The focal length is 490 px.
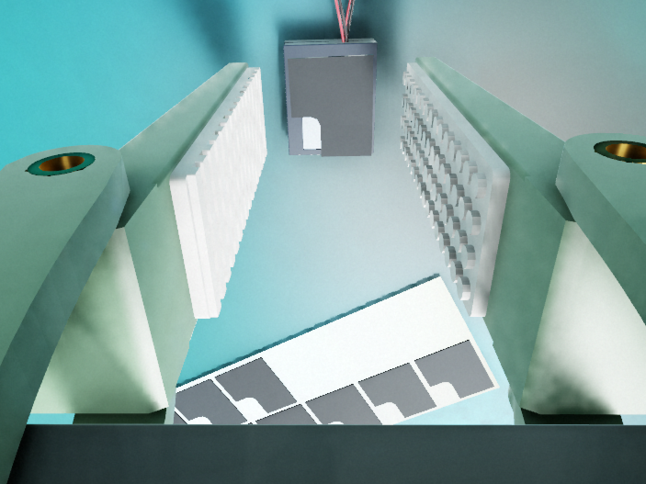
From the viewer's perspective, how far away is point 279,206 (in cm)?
16.0

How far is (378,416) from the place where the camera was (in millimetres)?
208

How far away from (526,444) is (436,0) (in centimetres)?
13.0

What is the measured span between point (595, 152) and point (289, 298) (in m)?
0.143

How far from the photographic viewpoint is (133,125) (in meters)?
0.147

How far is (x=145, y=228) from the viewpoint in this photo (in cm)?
4.9

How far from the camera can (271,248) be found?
0.553ft

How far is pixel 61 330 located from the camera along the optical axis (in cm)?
3.1

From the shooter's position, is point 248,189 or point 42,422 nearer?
point 248,189

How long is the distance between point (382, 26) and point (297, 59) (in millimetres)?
26

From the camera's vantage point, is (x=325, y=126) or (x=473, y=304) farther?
(x=325, y=126)

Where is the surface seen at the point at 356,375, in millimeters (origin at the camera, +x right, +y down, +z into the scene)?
(13, 53, 196)

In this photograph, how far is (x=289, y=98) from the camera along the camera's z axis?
133 mm

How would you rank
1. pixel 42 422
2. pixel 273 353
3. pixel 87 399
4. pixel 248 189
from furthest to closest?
pixel 42 422 → pixel 273 353 → pixel 248 189 → pixel 87 399

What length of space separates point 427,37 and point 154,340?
11.6cm

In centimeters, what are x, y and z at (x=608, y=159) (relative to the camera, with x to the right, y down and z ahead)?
(2.5, -0.7, 4.3)

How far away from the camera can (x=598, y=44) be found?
13.5cm

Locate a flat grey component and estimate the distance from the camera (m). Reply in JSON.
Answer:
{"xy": [305, 127], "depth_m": 0.137}
